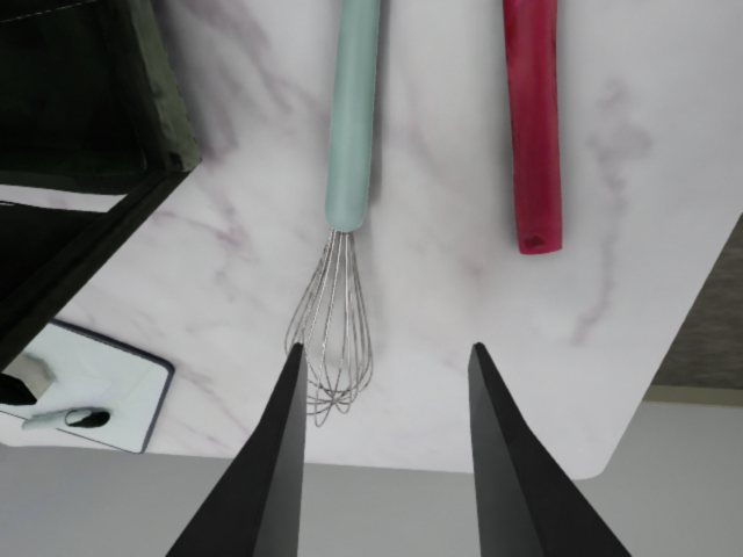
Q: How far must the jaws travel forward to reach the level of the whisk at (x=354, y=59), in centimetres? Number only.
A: 10.2
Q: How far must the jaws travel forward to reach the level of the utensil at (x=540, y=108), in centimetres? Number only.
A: 9.7
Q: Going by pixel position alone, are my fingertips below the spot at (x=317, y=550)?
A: no
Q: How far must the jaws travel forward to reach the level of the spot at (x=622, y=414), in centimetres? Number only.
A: 11.1
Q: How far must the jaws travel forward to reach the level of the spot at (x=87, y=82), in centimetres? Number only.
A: 12.9
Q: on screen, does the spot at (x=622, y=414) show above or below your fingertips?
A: below
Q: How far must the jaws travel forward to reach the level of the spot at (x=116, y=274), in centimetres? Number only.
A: 15.1
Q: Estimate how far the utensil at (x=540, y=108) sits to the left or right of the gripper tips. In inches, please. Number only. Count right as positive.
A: 2.6
